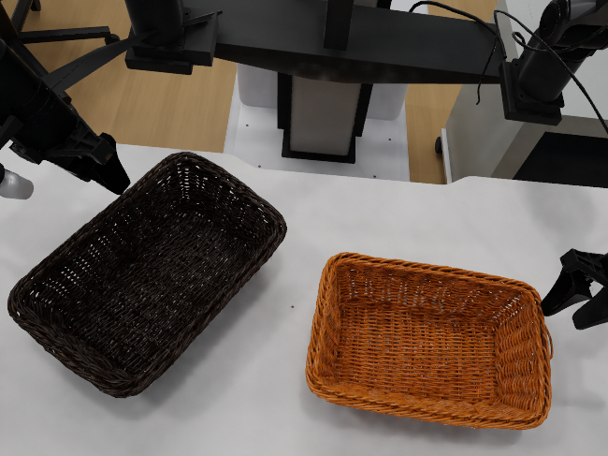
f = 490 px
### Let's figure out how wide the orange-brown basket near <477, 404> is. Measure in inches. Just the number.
8.1

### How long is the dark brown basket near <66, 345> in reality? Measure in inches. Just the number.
11.7

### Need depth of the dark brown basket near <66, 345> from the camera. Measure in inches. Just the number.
21.3

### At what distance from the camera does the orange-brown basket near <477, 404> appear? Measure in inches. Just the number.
25.1

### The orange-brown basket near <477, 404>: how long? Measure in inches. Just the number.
11.8

